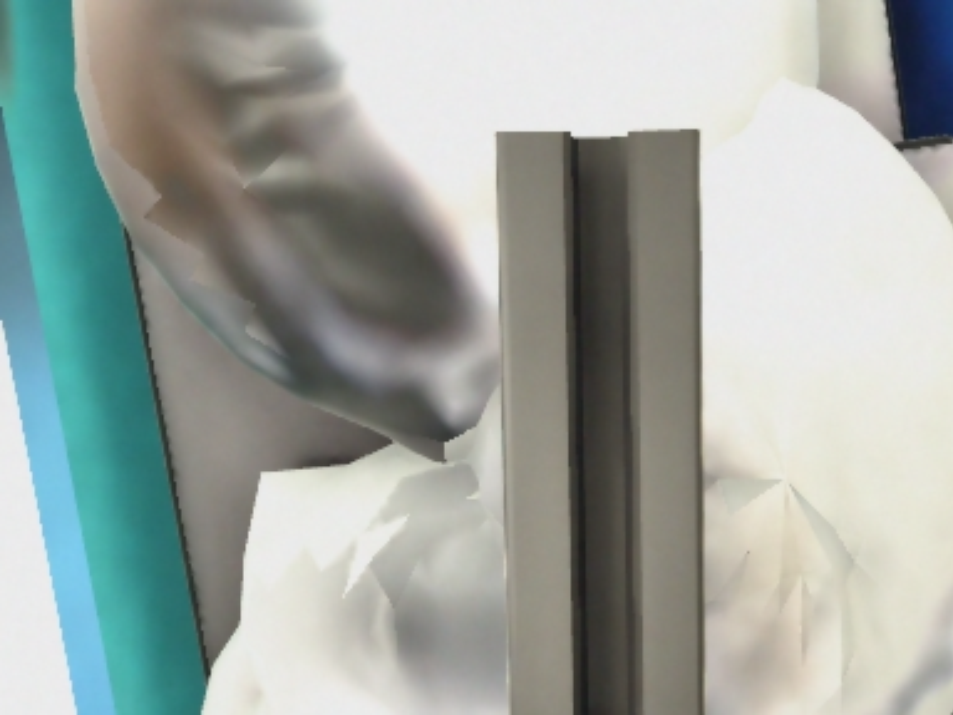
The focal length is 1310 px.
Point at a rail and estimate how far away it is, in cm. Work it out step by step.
Position in the image: (591, 256)
Endpoints: (501, 423), (704, 421)
Span in the image = √((704 - 501)² + (423 - 421)²) = 203 px
True span ≈ 2.0 cm
Depth = focal length × true span / span in the image = 1310 × 2.0 / 203 = 12.9 cm
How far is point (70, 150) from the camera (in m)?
0.23
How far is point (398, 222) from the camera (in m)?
0.18
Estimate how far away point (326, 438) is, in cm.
22.2
